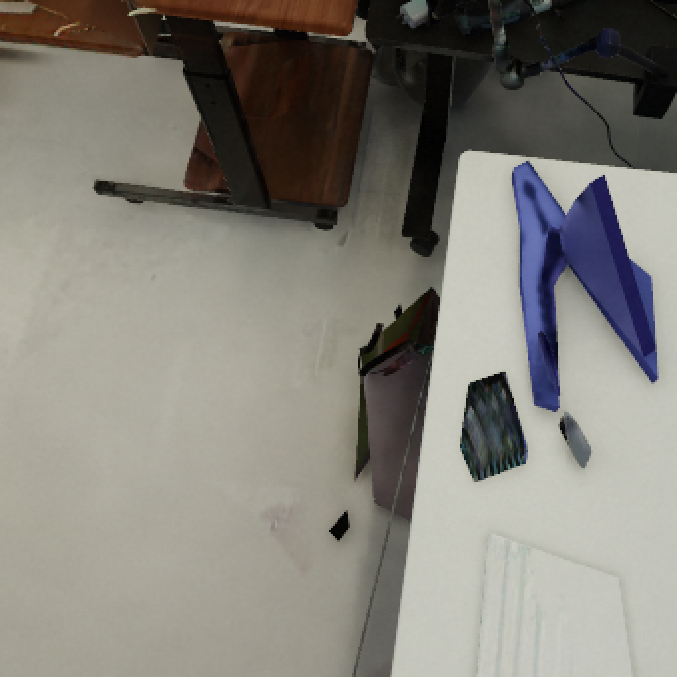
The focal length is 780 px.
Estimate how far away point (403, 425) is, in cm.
149.3
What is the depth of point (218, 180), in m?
1.891
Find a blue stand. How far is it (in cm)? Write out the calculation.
Pixel: (586, 247)
Edge pixels: (519, 288), (652, 278)
Apparent span = √((652 - 519)² + (288 - 278)²) = 133 px
True span ≈ 17.2 cm
Distance from the camera = focal length × true span / apparent span = 780 × 17.2 / 133 = 100.9 cm
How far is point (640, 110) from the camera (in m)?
1.270
